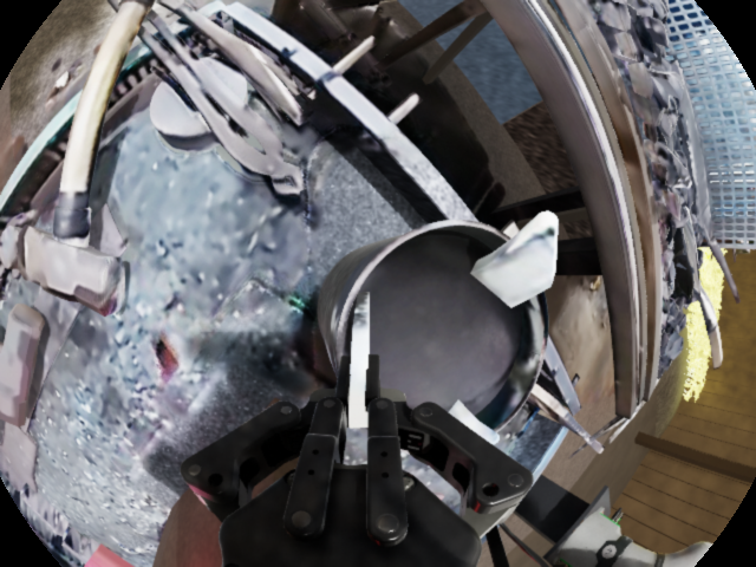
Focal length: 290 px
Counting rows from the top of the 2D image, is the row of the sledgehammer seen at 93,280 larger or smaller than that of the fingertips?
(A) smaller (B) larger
(A)
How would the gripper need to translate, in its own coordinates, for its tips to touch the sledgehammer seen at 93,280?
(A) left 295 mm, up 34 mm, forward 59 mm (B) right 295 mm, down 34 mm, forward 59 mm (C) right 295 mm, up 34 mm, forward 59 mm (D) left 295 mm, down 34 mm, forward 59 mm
(A)
